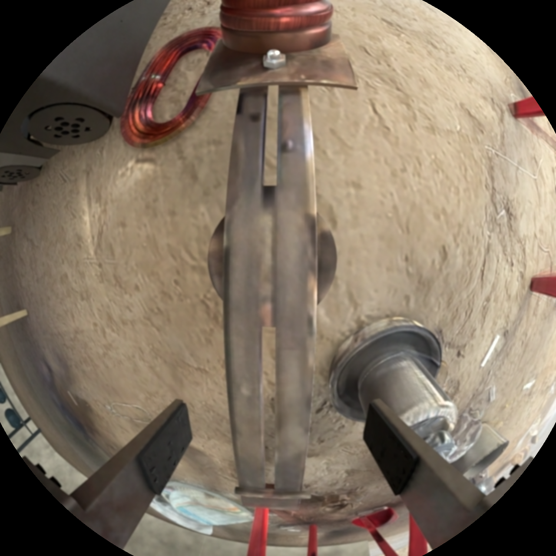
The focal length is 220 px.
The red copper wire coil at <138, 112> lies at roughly 261 mm from the camera.
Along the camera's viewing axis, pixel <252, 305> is 159 mm out.
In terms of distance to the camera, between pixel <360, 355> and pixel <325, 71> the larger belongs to pixel <360, 355>.
